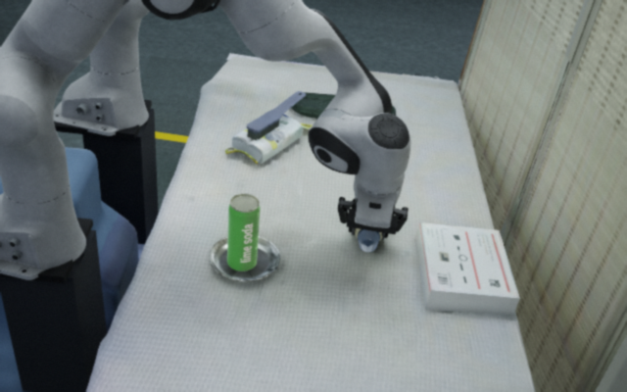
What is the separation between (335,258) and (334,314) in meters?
0.153

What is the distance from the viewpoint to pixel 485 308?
1295 mm

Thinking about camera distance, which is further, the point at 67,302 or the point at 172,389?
the point at 67,302

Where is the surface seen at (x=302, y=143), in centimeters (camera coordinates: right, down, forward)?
(-2.8, -12.9, 173.0)

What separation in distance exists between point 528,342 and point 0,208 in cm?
117.9

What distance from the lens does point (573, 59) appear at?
4.892 feet

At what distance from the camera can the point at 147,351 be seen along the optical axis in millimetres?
1155

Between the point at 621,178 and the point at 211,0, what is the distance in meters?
0.819

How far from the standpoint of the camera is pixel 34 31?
1.037 meters

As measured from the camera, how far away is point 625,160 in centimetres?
129.8

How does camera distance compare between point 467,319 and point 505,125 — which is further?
point 505,125

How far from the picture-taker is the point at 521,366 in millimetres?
1206

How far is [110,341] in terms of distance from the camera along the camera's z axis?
116.5cm

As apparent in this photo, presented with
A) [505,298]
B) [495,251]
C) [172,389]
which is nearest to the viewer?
[172,389]

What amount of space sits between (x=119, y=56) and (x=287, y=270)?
647 millimetres

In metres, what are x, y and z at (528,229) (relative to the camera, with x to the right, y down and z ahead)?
(0.512, 0.080, 1.675)

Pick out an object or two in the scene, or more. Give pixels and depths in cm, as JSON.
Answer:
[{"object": "silver metal plate", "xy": [270, 263], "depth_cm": 135.7}, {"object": "white box", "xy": [455, 252], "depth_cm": 137.0}, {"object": "green drink can", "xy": [244, 240], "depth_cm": 128.0}]

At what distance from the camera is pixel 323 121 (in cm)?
120.4
